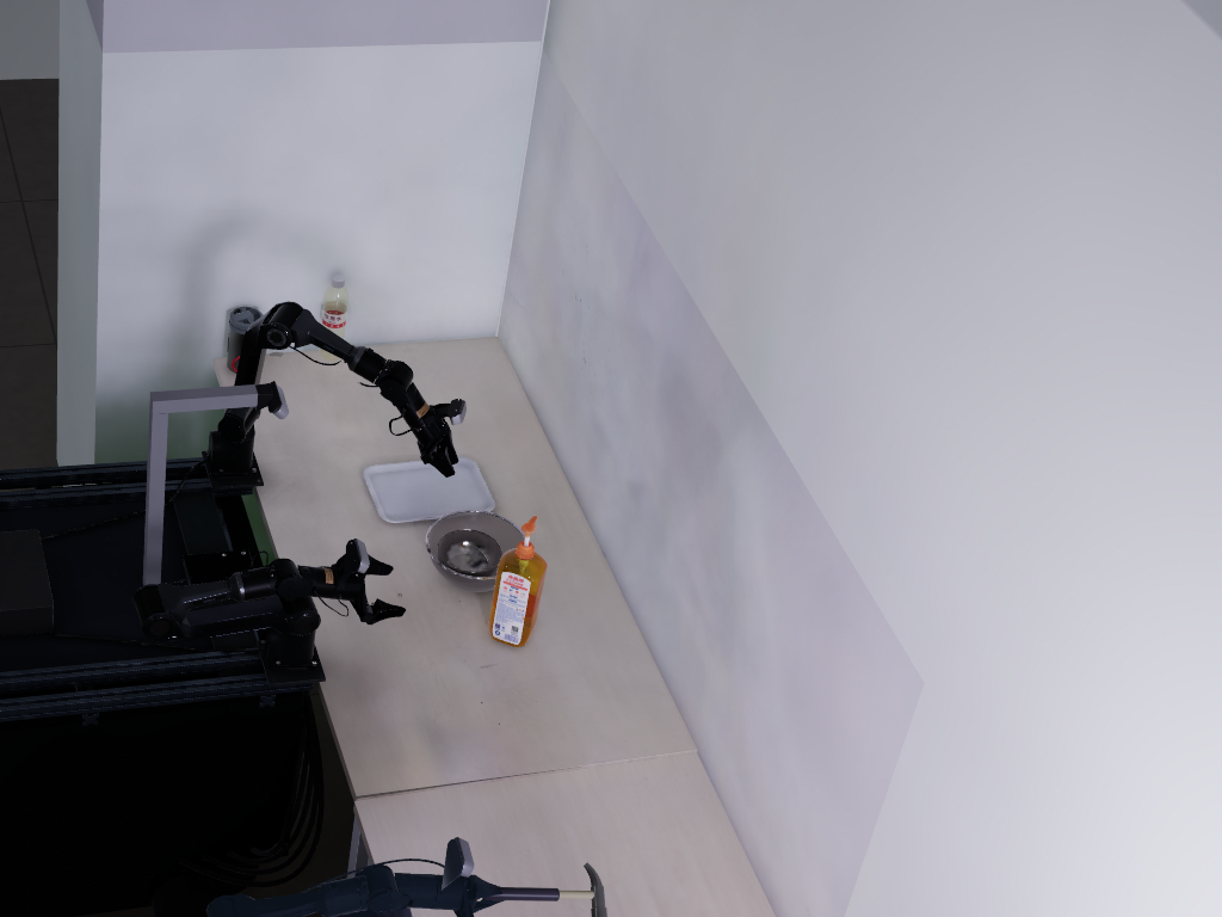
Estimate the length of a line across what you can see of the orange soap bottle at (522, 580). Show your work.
True size ≈ 9.8 cm
Endpoints: (496, 575), (544, 585)
Size in pixels = √((544 - 496)² + (585 - 575)²) = 49 px
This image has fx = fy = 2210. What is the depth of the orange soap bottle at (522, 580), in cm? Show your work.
Distance = focal length × true size / size in pixels = 2210 × 9.8 / 49 = 442.0 cm
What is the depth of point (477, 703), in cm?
437.4
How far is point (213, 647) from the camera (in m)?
4.379
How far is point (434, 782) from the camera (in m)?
4.192
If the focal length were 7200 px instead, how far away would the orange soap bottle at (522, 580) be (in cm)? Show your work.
Distance = focal length × true size / size in pixels = 7200 × 9.8 / 49 = 1440.0 cm
